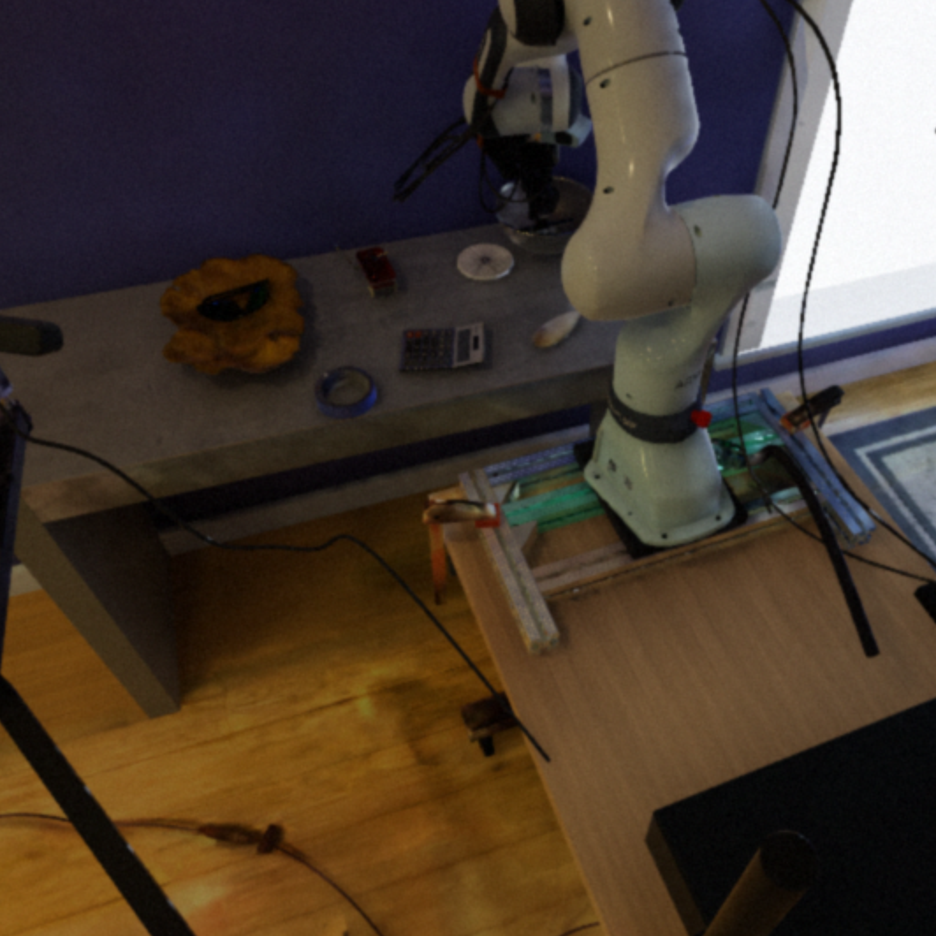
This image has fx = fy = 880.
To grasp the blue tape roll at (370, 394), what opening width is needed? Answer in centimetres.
10
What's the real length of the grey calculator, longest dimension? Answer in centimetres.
14
